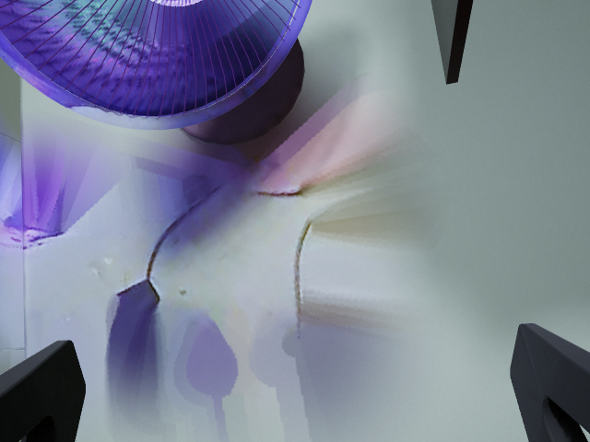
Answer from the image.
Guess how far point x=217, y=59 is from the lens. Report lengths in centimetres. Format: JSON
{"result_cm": 71.0}

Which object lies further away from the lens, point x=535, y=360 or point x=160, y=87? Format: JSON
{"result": "point x=160, y=87"}

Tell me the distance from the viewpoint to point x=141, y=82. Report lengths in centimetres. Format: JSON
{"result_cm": 65.6}

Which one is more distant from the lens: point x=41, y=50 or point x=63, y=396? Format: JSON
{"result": "point x=41, y=50"}

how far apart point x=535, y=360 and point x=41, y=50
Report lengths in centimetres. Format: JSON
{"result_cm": 59.0}

